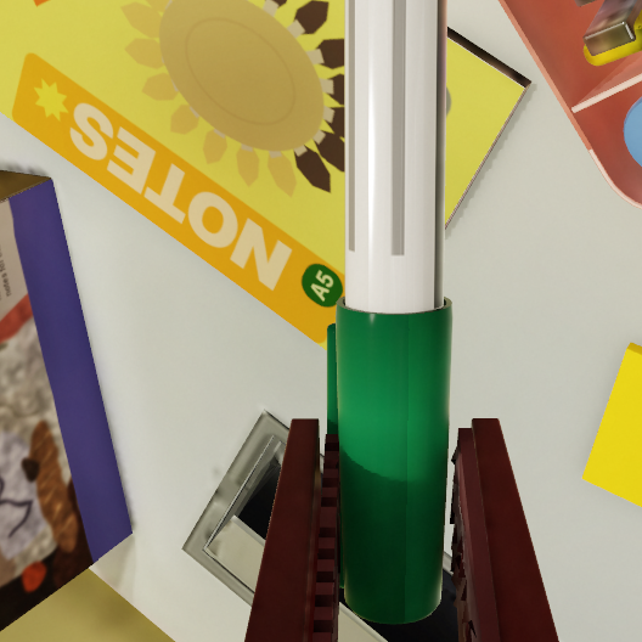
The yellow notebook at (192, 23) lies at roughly 0.512 m from the camera.
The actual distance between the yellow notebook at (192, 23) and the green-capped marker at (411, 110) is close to 0.381 m.
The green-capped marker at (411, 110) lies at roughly 0.151 m from the camera.
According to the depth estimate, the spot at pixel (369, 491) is 0.163 m from the camera.
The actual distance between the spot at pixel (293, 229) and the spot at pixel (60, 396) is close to 0.194 m.
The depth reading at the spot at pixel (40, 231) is 0.620 m.
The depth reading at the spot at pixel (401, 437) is 0.160 m.
